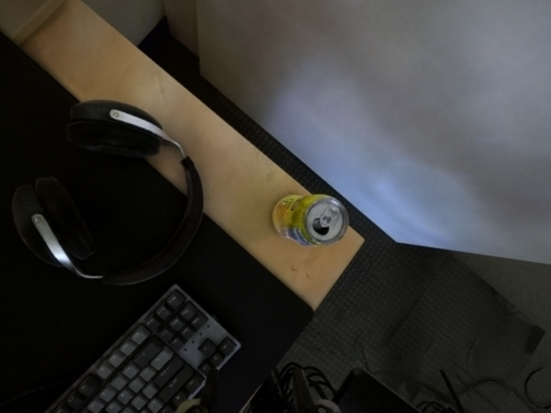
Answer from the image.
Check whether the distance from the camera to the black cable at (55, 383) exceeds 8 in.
Yes
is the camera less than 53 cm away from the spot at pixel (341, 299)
No
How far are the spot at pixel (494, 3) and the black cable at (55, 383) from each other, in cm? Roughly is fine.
~77 cm
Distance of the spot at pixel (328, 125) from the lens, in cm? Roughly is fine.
~85 cm
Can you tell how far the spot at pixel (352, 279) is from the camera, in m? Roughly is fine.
~1.28 m
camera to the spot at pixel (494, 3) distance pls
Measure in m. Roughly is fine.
~0.38 m
